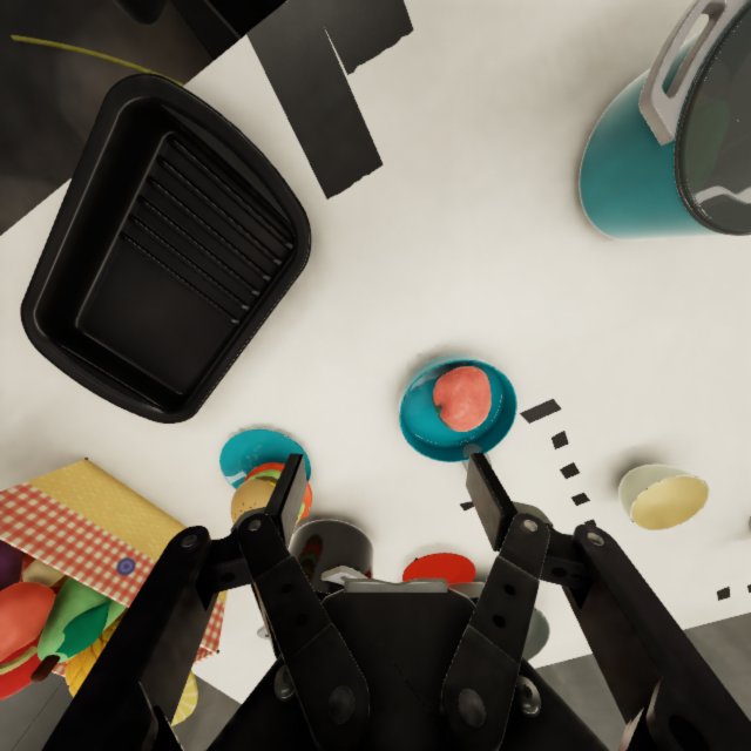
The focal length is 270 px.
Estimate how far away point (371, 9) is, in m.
0.179
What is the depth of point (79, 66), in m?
0.731
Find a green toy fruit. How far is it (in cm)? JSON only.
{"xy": [67, 634], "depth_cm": 23.4}
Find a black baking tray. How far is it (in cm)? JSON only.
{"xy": [210, 257], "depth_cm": 23.0}
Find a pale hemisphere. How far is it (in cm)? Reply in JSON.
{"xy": [653, 499], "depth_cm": 32.7}
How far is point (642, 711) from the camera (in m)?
0.062
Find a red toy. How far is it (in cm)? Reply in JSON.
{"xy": [454, 387], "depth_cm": 23.2}
